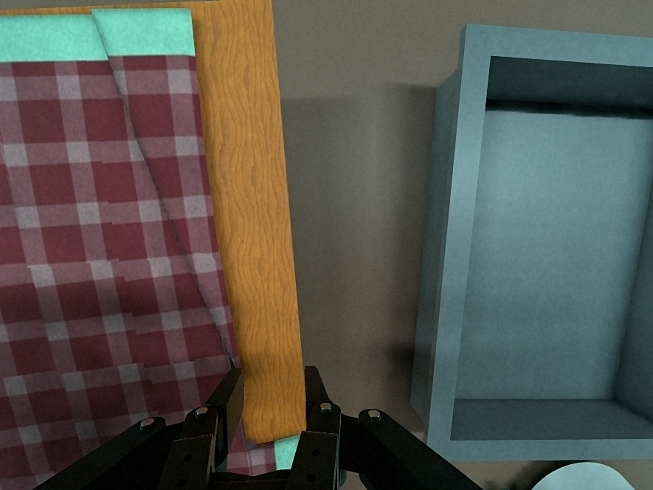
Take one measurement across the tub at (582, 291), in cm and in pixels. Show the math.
Physical size ≈ 37.8 cm
Opposite edges: (578, 459), (614, 34)
Size in pixels = √((614 - 578)² + (459 - 34)²) = 427 px
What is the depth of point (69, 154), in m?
0.182
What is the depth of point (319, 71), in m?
0.277
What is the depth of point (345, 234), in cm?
29.9
